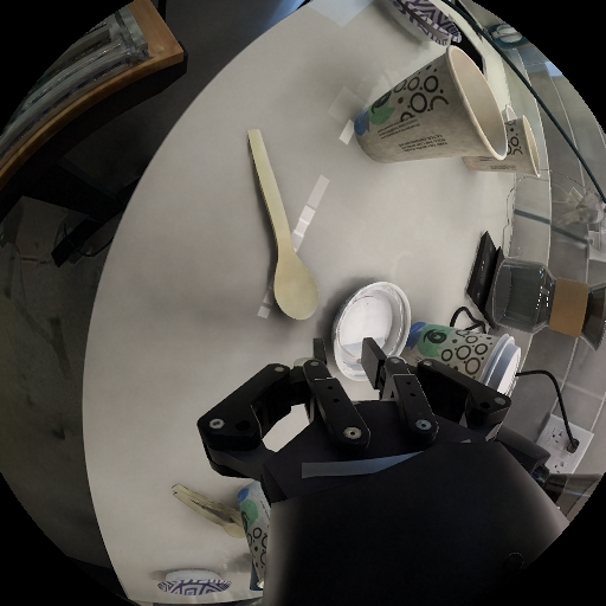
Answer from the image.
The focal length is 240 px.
**how far apart the black scale at (484, 296) and the cream utensil at (292, 291)**
The black scale at (484, 296) and the cream utensil at (292, 291) sit about 33.9 cm from each other.

**Looking at this photo, what's the depth of the white lid at (505, 362)?**
The camera is separated from the white lid at (505, 362) by 14.3 cm.

**What distance separates the spot at pixel (420, 100) from the camera?**
The image puts the spot at pixel (420, 100) at a depth of 10.0 cm.

**In terms of distance to the camera, which is greater: the glass coffee carafe at (515, 298) or the spot at pixel (368, 300)?**
In this photo, of the glass coffee carafe at (515, 298) and the spot at pixel (368, 300), the more distant one is the glass coffee carafe at (515, 298).

